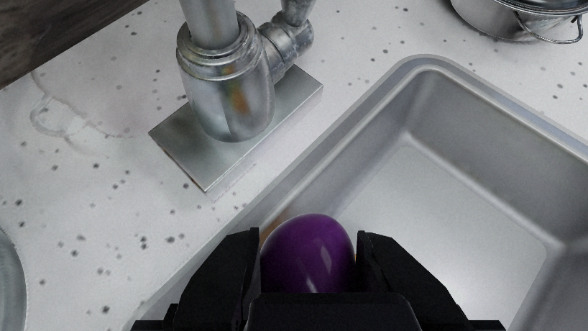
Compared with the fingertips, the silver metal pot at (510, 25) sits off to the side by 138 mm right.
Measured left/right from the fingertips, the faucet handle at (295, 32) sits 4 mm left.
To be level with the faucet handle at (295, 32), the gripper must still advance 66 mm.
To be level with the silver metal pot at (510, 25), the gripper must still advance 115 mm.
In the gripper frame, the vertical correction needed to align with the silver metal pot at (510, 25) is 90 mm up.
